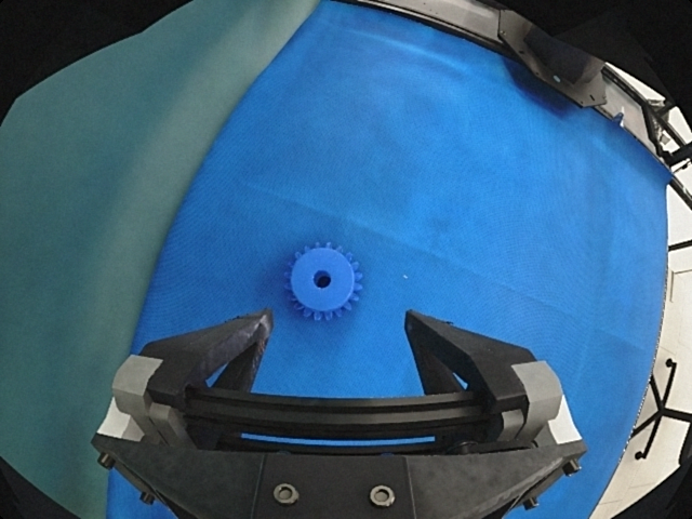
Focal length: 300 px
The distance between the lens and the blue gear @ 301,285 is 22.8 cm.
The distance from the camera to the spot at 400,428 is 7.6 cm.
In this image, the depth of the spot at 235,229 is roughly 28.1 cm.
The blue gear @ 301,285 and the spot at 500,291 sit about 20.0 cm from each other.
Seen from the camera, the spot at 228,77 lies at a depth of 28.0 cm.
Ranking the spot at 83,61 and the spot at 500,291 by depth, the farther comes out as the spot at 500,291.
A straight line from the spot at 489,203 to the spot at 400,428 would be 27.8 cm long.
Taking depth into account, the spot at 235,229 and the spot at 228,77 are 18.3 cm apart.
